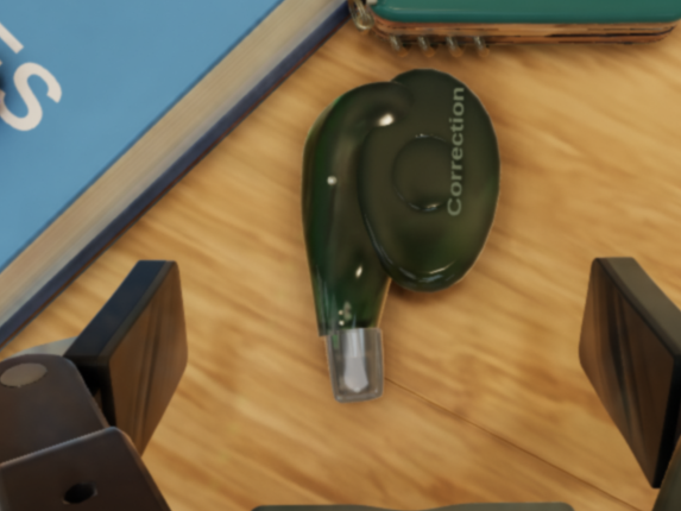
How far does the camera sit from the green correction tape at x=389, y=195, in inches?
6.9 inches
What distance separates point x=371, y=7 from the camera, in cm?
18.6 centimetres
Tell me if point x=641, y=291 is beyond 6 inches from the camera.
no
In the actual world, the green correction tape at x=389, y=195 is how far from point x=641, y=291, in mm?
78 millimetres
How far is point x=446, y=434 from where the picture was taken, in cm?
18.8 centimetres
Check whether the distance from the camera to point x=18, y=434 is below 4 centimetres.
no
